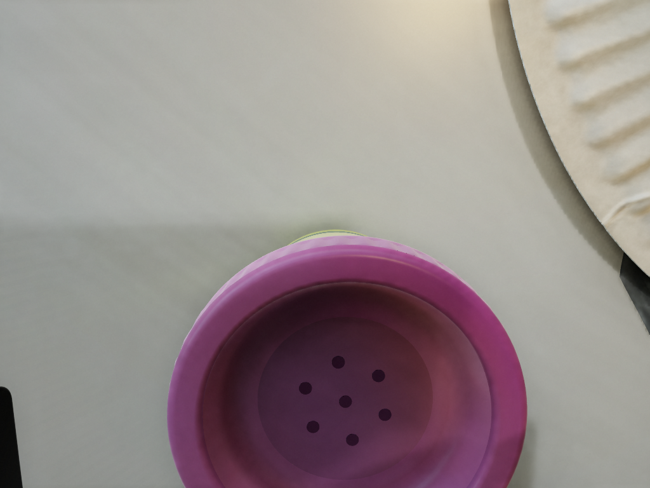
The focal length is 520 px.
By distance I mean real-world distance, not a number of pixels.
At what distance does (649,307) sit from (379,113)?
0.269 ft

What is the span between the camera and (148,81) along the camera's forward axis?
0.117 metres

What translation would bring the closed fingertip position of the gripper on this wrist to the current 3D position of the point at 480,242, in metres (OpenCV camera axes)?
(0.035, -0.026, 0.043)

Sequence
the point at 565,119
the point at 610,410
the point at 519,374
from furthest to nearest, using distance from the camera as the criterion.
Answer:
the point at 610,410
the point at 565,119
the point at 519,374

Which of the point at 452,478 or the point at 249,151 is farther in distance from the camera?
the point at 249,151

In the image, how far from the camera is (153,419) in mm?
132

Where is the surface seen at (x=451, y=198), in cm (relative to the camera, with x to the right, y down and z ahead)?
(3.0, -1.1, 12.3)

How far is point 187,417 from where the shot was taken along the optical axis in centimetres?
7.2

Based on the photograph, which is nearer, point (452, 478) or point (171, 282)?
point (452, 478)

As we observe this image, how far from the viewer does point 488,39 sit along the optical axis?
0.381ft

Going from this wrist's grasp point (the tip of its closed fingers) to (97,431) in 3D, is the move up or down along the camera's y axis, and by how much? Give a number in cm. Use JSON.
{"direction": "down", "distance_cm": 2.3}

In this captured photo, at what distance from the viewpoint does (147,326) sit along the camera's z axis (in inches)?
5.01

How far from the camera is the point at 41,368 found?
0.129 metres

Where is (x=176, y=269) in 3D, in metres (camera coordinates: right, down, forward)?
(-0.036, 0.006, 0.125)

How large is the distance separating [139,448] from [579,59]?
0.139 m

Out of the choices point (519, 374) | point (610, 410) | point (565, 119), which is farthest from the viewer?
point (610, 410)

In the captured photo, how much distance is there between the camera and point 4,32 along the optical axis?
4.50 inches

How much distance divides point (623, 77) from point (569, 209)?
0.101 feet

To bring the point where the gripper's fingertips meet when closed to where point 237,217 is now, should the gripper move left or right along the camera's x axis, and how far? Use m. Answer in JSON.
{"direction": "left", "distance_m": 0.023}

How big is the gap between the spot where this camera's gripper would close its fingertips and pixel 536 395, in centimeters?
7.3

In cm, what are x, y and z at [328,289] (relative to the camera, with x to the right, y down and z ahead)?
(0.1, 0.7, 7.5)

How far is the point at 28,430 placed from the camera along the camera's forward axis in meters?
0.132

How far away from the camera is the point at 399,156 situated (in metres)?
0.121

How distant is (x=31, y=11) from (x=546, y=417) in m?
0.156

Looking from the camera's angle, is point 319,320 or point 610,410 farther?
point 610,410

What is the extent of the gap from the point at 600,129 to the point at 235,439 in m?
0.097
